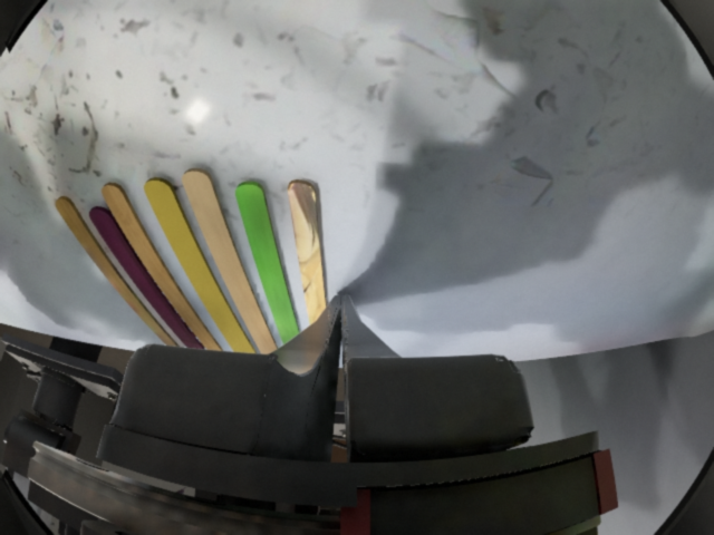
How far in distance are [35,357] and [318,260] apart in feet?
1.410

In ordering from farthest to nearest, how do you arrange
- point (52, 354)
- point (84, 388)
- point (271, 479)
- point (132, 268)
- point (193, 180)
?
1. point (84, 388)
2. point (52, 354)
3. point (132, 268)
4. point (193, 180)
5. point (271, 479)

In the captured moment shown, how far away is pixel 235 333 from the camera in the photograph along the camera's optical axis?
0.567 feet

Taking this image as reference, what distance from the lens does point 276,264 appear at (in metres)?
0.126

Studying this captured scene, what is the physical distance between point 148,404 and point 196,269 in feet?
0.357

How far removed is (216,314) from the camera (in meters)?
0.157

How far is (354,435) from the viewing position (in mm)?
28

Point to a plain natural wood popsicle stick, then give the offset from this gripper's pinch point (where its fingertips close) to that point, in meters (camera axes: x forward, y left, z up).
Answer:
(151, 263), offset (-0.018, 0.084, 0.013)

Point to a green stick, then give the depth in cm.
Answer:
(268,259), 12.3 cm

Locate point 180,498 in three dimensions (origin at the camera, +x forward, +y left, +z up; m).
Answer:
(0.028, 0.021, -0.027)

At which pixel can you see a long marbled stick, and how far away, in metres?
[301, 202], 0.102 metres

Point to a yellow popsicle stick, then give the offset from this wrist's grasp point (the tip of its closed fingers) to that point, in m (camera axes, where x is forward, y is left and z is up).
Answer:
(155,195), offset (-0.047, 0.062, 0.036)

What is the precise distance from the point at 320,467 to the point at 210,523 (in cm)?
1.7

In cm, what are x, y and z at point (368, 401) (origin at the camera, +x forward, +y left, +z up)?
(3.0, -0.1, -1.3)

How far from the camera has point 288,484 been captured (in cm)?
2.5

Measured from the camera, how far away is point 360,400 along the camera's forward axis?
0.030 m

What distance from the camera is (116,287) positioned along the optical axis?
140 millimetres

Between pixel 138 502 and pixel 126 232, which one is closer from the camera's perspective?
pixel 138 502

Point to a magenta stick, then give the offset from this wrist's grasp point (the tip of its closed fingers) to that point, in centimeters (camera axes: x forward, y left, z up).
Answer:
[156,300], offset (0.6, 9.8, -0.6)

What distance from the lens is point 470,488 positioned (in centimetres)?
2.6

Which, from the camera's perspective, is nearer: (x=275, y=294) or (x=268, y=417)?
(x=268, y=417)
